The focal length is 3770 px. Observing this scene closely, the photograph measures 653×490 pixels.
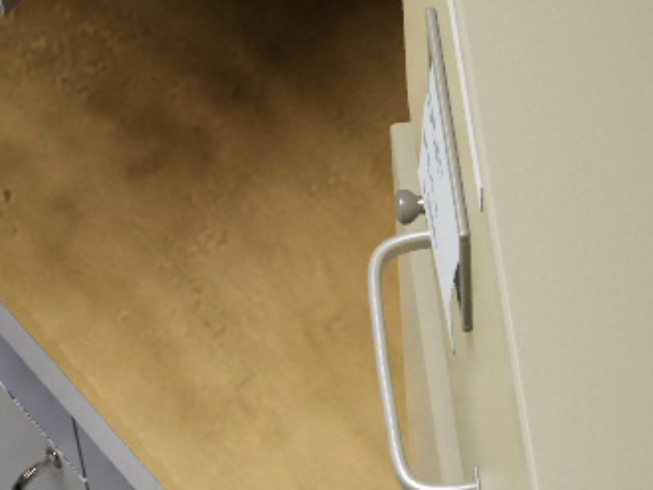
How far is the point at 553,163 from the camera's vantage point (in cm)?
103.2

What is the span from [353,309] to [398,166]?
0.471 metres

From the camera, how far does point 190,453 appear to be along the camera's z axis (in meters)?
1.866

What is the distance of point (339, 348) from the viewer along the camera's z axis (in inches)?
74.58

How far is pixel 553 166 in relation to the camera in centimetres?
103.1

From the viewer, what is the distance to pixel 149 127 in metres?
1.971

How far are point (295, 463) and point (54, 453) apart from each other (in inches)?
9.61

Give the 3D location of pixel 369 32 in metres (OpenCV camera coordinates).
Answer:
(0.022, -0.113, 1.997)

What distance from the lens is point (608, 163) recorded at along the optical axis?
3.382 ft

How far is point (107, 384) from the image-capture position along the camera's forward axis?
188.9cm

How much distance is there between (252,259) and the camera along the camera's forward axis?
192.5 cm

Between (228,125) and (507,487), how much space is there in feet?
2.944

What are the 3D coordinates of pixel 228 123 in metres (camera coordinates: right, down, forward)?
(-0.051, -0.064, 1.970)

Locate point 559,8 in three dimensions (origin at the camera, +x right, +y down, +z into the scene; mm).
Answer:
(65, -66, 1059)

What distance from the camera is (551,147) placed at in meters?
1.035
